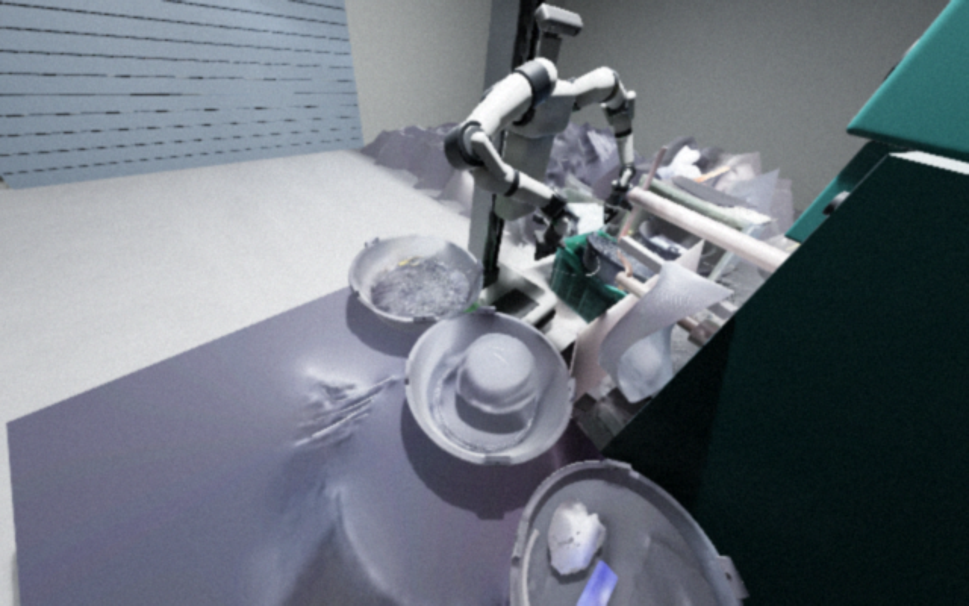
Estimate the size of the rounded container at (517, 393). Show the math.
Actual size ≈ 20.9 cm
Edges: (457, 373), (538, 373)
Size in the image = 538 − 457 = 81 px
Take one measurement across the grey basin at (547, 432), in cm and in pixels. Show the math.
Actual size ≈ 38.9 cm
Edges: (429, 328), (549, 449)
Size in the image = √((549 − 429)² + (449 − 328)²) = 170 px
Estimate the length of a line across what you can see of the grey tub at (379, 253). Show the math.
Actual size ≈ 38.1 cm
Edges: (348, 282), (482, 282)
Size in the image = 482 − 348 = 134 px
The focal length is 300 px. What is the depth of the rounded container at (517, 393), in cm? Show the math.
Depth = focal length × actual size ÷ size in the image = 300 × 20.9 ÷ 81 = 77.4 cm
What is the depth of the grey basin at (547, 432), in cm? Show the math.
Depth = focal length × actual size ÷ size in the image = 300 × 38.9 ÷ 170 = 68.6 cm
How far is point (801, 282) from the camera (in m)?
0.40
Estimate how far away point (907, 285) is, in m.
0.33
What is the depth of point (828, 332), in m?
0.39
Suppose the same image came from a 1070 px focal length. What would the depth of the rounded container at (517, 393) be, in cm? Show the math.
Depth = focal length × actual size ÷ size in the image = 1070 × 20.9 ÷ 81 = 276.1 cm
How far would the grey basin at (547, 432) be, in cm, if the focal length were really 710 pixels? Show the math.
Depth = focal length × actual size ÷ size in the image = 710 × 38.9 ÷ 170 = 162.5 cm
